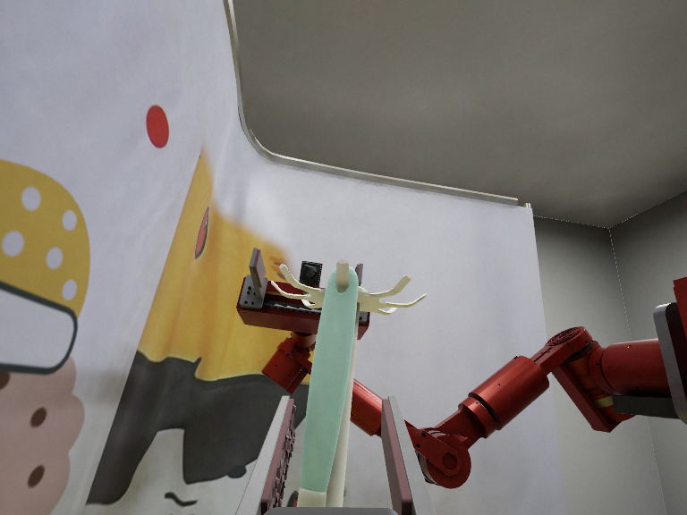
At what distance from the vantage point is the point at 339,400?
0.170m

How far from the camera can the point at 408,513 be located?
101 millimetres

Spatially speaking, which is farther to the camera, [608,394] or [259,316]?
[608,394]

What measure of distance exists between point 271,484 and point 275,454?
0.013 m

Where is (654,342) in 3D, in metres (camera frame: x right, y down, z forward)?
(0.428, 0.118, 0.463)

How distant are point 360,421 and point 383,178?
1.866 ft

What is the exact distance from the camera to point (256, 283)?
1.154ft

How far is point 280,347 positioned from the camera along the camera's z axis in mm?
569

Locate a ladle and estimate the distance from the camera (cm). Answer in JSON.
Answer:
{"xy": [319, 434], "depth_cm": 16.6}

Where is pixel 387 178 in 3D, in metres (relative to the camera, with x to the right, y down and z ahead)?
(0.113, -0.202, 0.859)

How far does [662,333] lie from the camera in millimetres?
413

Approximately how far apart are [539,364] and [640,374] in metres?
0.127

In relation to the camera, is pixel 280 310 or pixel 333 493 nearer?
pixel 333 493

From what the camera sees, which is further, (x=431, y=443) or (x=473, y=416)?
(x=473, y=416)

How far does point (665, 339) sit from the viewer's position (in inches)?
16.12

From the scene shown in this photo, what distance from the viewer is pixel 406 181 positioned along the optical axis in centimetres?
86.5

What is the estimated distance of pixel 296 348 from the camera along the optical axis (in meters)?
0.566

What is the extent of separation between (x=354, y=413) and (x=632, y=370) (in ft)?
1.328
